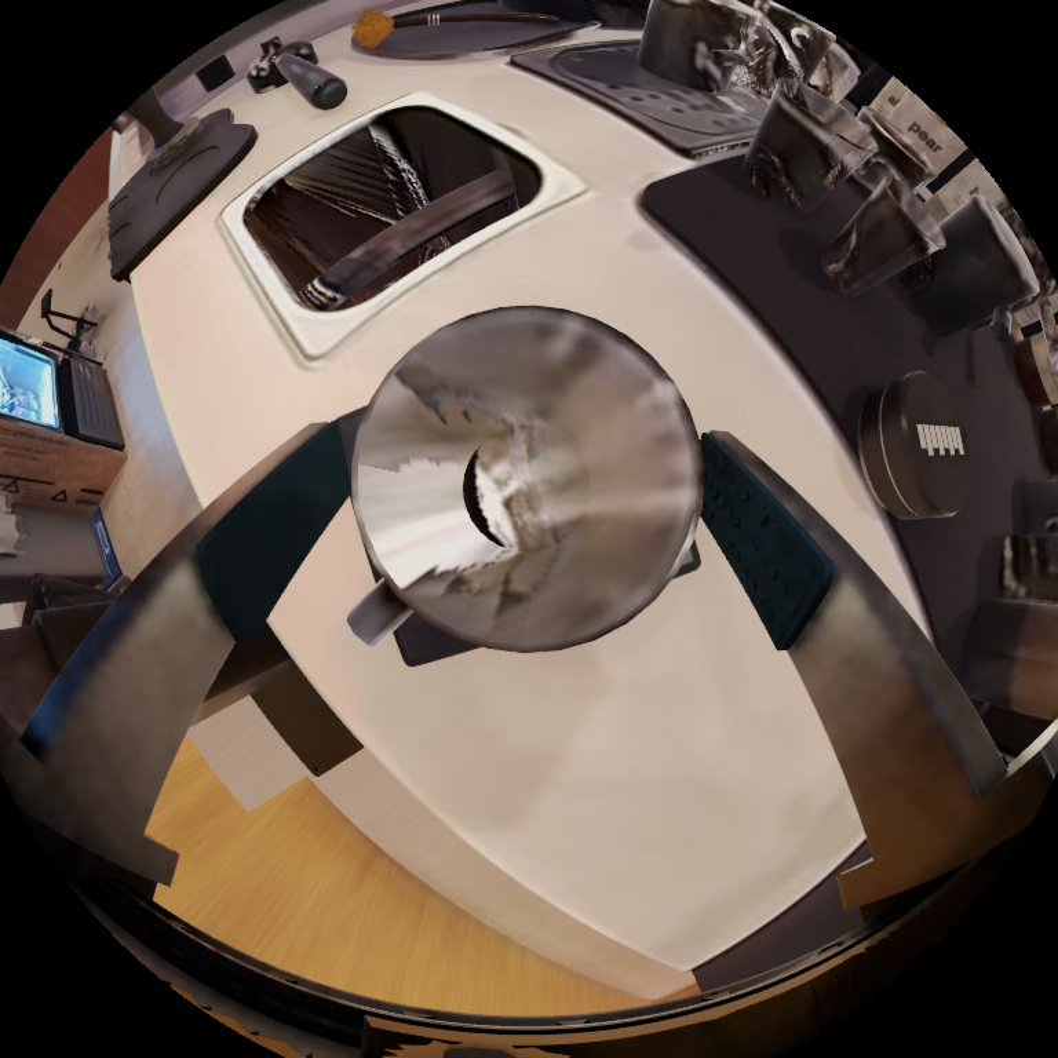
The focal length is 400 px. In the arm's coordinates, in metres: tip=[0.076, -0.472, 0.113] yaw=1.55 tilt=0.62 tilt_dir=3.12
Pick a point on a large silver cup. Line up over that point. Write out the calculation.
Large silver cup: pixel (470, 442)
Going straight down, the gripper lands at: (517, 467)
Error right in the image ~ -0.013 m
Error up in the image ~ 0.006 m
Image right, in the arm's axes = (cos(yaw), sin(yaw)) = (cos(1.55), sin(1.55)) = (0.021, 1.000)
Image up, in the arm's axes = (-sin(yaw), cos(yaw)) = (-1.000, 0.021)
Move = error right * image right + error up * image up = -0.013 * (0.021, 1.000) + 0.006 * (-1.000, 0.021) = (-0.006, -0.013) m
New position = tip + move = (0.076, -0.472) + (-0.006, -0.013) = (0.070, -0.485) m
Length of the move = sqrt((-0.006)**2 + (-0.013)**2) = 0.014 m
Lined up to begin with (within 0.02 m)? 0.014 < 0.02, so yes
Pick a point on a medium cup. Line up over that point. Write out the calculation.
Medium cup: pixel (781, 161)
Going straight down, the gripper lands at: (517, 467)
Error right in the image ~ 0.128 m
Error up in the image ~ 0.175 m
Image right, in the arm's axes = (cos(yaw), sin(yaw)) = (cos(1.55), sin(1.55)) = (0.021, 1.000)
Image up, in the arm's axes = (-sin(yaw), cos(yaw)) = (-1.000, 0.021)
Move = error right * image right + error up * image up = 0.128 * (0.021, 1.000) + 0.175 * (-1.000, 0.021) = (-0.172, 0.132) m
New position = tip + move = (0.076, -0.472) + (-0.172, 0.132) = (-0.096, -0.340) m
Length of the move = sqrt((-0.172)**2 + 0.132**2) = 0.217 m
Lined up to begin with (within 0.02 m)? 0.217 >= 0.02, so no
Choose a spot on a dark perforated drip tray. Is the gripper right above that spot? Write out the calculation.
Dark perforated drip tray: pixel (715, 116)
Going straight down, the gripper lands at: (517, 467)
Error right in the image ~ 0.123 m
Error up in the image ~ 0.266 m
Image right, in the arm's axes = (cos(yaw), sin(yaw)) = (cos(1.55), sin(1.55)) = (0.021, 1.000)
Image up, in the arm's axes = (-sin(yaw), cos(yaw)) = (-1.000, 0.021)
Move = error right * image right + error up * image up = 0.123 * (0.021, 1.000) + 0.266 * (-1.000, 0.021) = (-0.263, 0.129) m
New position = tip + move = (0.076, -0.472) + (-0.263, 0.129) = (-0.187, -0.343) m
Length of the move = sqrt((-0.263)**2 + 0.129**2) = 0.293 m
Lined up (within 0.02 m)? 0.293 >= 0.02, so no
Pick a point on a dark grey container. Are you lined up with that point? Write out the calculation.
Dark grey container: pixel (929, 314)
Going straight down, the gripper lands at: (517, 467)
Error right in the image ~ 0.252 m
Error up in the image ~ 0.125 m
Image right, in the arm's axes = (cos(yaw), sin(yaw)) = (cos(1.55), sin(1.55)) = (0.021, 1.000)
Image up, in the arm's axes = (-sin(yaw), cos(yaw)) = (-1.000, 0.021)
Move = error right * image right + error up * image up = 0.252 * (0.021, 1.000) + 0.125 * (-1.000, 0.021) = (-0.120, 0.255) m
New position = tip + move = (0.076, -0.472) + (-0.120, 0.255) = (-0.044, -0.217) m
Length of the move = sqrt((-0.120)**2 + 0.255**2) = 0.282 m
Lined up (within 0.02 m)? 0.282 >= 0.02, so no
